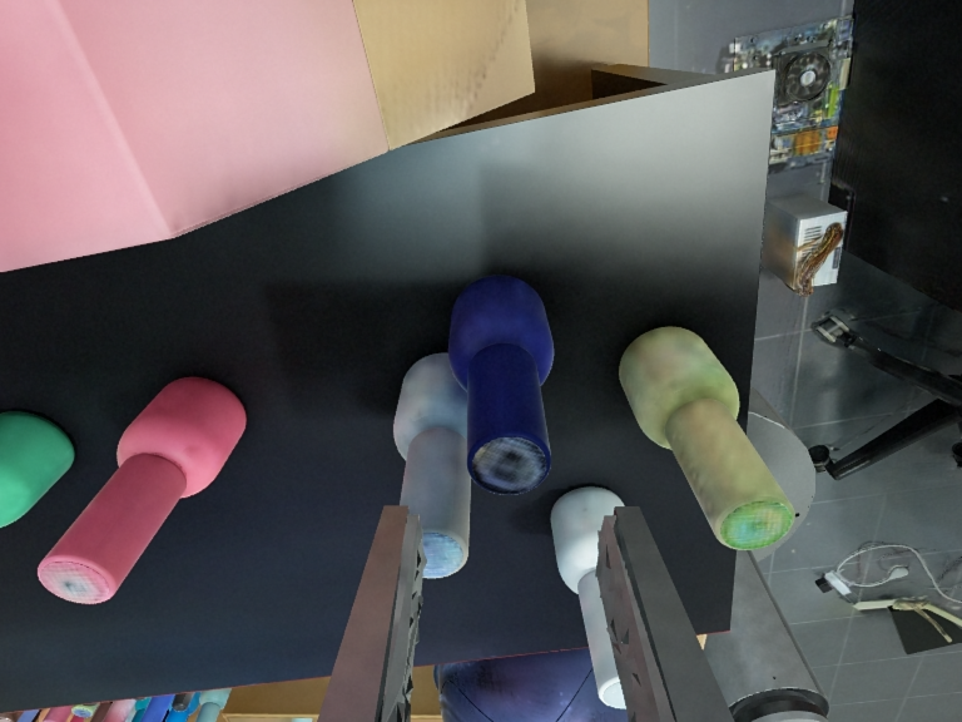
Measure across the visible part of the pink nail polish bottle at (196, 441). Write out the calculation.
True size ≈ 3.0 cm
Edges: (144, 410), (226, 459)
Size in the image = √((226 - 144)² + (459 - 410)²) = 96 px
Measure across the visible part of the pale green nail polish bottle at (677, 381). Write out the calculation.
True size ≈ 3.0 cm
Edges: (630, 404), (720, 362)
Size in the image = √((720 - 630)² + (404 - 362)²) = 99 px
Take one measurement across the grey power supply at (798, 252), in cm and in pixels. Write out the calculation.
True size ≈ 21.3 cm
Edges: (793, 291), (808, 194)
Size in the image = √((808 - 793)² + (291 - 194)²) = 98 px
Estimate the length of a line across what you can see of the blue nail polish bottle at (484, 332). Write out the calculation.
True size ≈ 2.9 cm
Edges: (449, 335), (549, 328)
Size in the image = √((549 - 449)² + (335 - 328)²) = 100 px
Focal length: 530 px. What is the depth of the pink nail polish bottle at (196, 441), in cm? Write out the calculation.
Distance = focal length · true size / size in the image = 530 · 3.0 / 96 = 16.6 cm
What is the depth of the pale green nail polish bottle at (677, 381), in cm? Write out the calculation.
Distance = focal length · true size / size in the image = 530 · 3.0 / 99 = 16.1 cm
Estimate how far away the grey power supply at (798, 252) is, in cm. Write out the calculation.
Distance = focal length · true size / size in the image = 530 · 21.3 / 98 = 115.2 cm
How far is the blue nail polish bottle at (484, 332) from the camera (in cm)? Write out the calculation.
Distance = focal length · true size / size in the image = 530 · 2.9 / 100 = 15.4 cm
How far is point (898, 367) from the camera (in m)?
1.22
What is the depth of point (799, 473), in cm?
110.1
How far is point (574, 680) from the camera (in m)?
0.28
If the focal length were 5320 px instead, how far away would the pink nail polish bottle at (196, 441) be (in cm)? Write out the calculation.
Distance = focal length · true size / size in the image = 5320 · 3.0 / 96 = 166.2 cm
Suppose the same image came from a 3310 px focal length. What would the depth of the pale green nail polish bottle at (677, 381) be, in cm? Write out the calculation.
Distance = focal length · true size / size in the image = 3310 · 3.0 / 99 = 100.3 cm
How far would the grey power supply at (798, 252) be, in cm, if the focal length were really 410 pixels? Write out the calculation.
Distance = focal length · true size / size in the image = 410 · 21.3 / 98 = 89.1 cm
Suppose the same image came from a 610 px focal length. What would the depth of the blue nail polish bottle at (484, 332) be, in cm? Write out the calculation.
Distance = focal length · true size / size in the image = 610 · 2.9 / 100 = 17.7 cm
